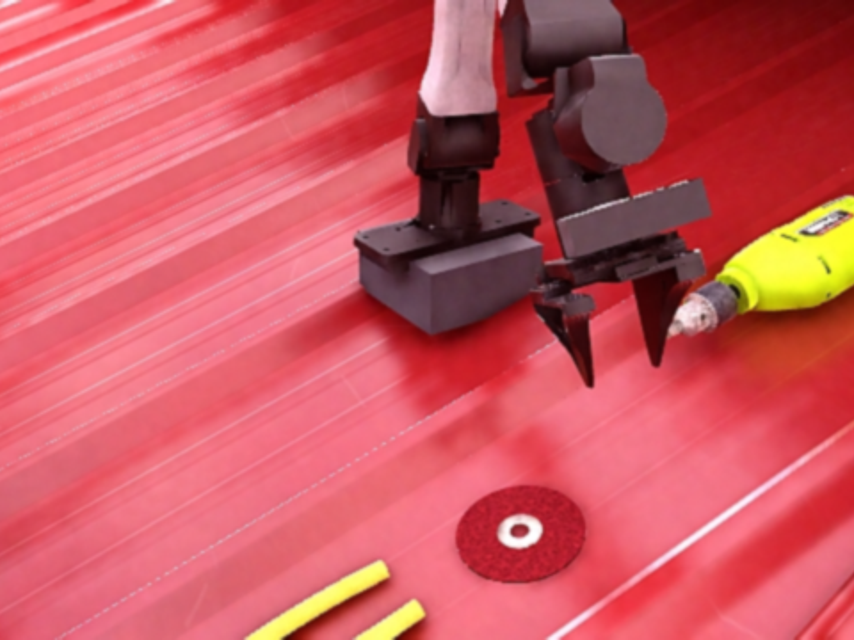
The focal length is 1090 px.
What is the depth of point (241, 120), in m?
1.754
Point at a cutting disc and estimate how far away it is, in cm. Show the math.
Location: (547, 521)
Edge pixels: (455, 534), (585, 534)
Apparent size = 585 - 455 = 130 px
Real size: about 10.4 cm
Depth = focal length * real size / apparent size = 1090 * 10.4 / 130 = 87.2 cm
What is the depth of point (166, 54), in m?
2.080
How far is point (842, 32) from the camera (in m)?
1.444
